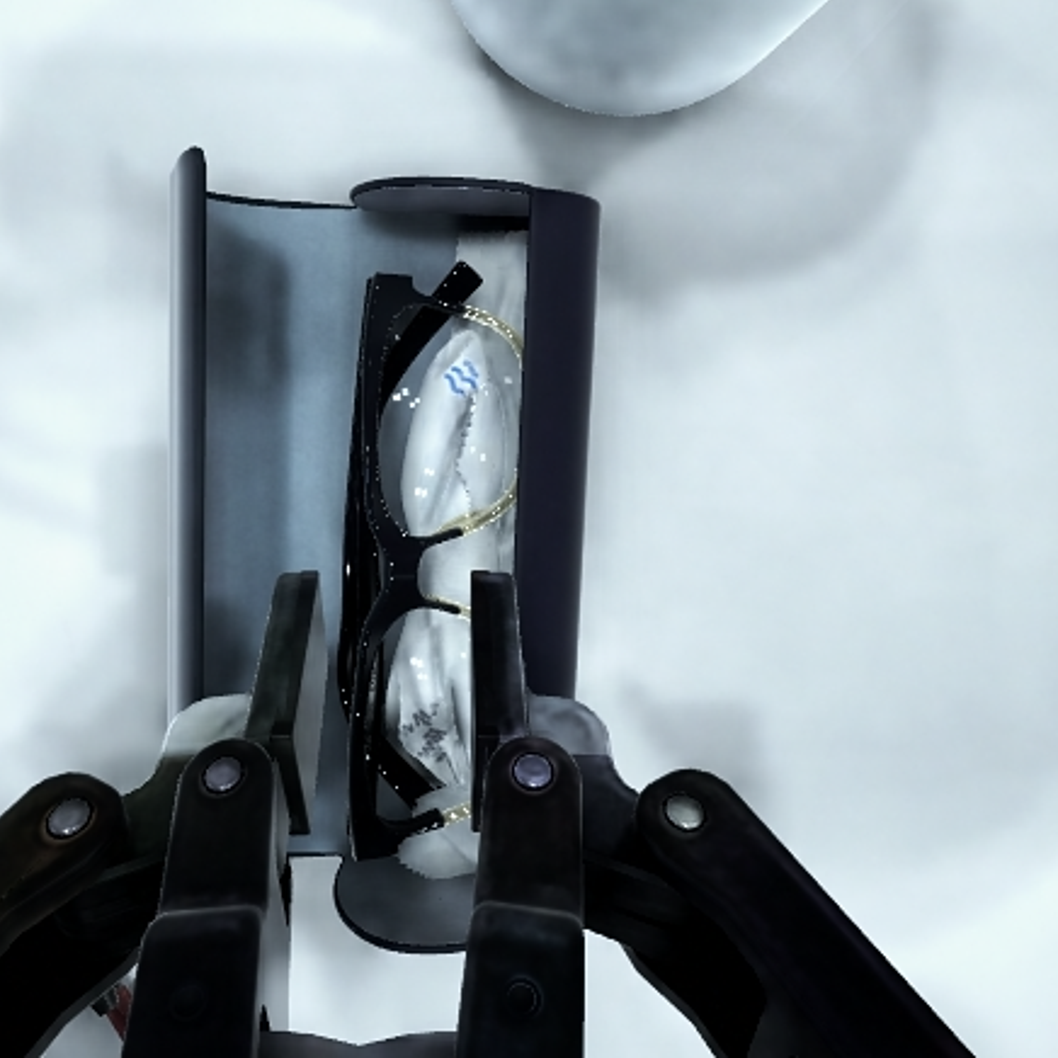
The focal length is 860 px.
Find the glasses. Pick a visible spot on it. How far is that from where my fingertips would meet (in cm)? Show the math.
Where the fingertips would meet: at (398, 609), depth: about 15.6 cm
Glasses: at (408, 421), depth: about 18.7 cm
Ahead = object depth - fingertip depth = 18.7 - 15.6 = 3.1 cm
Right of the fingertips: about 0.0 cm
Down from the fingertips: about -3.5 cm
Total distance = sqrt(ahead^2 + right^2 + down^2) = sqrt(3.1^2 + 0.0^2 + (-3.5)^2) = 4.7 cm
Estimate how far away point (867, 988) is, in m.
0.088
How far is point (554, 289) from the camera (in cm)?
18.2
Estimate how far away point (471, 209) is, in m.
0.197
